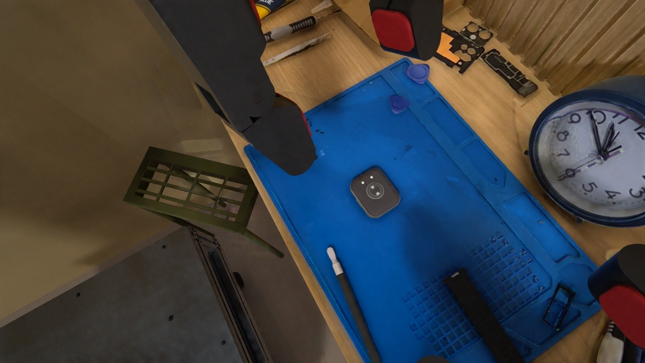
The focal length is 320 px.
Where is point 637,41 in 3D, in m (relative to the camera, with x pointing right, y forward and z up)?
(0.264, 0.270, 0.117)

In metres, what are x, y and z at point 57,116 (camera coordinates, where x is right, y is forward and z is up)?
(-0.481, 0.586, 0.118)

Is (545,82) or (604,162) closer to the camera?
(604,162)

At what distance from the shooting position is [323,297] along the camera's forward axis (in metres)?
0.308

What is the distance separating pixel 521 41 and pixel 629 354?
1.045 ft

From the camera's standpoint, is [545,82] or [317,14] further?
[317,14]

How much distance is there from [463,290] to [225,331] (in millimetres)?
502

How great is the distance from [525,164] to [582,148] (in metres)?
0.061

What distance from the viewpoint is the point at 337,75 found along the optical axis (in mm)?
396

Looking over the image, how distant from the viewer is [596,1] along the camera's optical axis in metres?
0.289

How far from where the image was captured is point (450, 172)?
338 millimetres

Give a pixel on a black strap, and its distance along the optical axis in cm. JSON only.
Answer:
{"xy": [469, 301], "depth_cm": 29.0}

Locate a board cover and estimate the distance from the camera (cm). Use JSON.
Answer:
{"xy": [448, 38], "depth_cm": 39.8}

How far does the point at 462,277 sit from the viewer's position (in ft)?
0.976

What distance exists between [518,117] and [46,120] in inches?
29.52

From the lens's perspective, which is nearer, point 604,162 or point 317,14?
point 604,162

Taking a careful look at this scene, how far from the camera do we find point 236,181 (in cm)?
70.3

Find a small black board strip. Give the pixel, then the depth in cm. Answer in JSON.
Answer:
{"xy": [492, 61], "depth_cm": 37.9}

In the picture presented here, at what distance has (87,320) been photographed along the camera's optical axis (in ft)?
2.161

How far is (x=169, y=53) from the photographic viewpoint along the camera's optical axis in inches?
23.46
